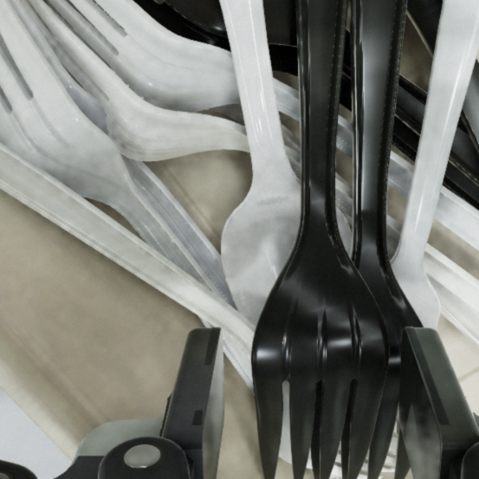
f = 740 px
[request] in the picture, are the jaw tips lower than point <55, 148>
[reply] yes
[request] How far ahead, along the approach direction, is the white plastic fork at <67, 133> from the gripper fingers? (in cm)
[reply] 1.1
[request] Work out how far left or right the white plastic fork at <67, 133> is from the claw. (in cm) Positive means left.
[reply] 4.7
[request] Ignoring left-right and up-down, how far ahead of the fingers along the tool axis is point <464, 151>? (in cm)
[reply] 3.1
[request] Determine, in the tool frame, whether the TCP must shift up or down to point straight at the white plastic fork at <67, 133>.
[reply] up
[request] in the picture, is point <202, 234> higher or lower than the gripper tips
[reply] higher
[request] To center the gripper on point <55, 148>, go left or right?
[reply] left
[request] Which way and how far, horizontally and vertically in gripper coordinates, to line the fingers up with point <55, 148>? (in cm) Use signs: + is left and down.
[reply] (5.0, -4.3)
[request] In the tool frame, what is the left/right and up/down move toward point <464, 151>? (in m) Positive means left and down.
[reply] (-0.034, -0.037)
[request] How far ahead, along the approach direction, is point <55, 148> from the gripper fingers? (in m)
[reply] 0.012
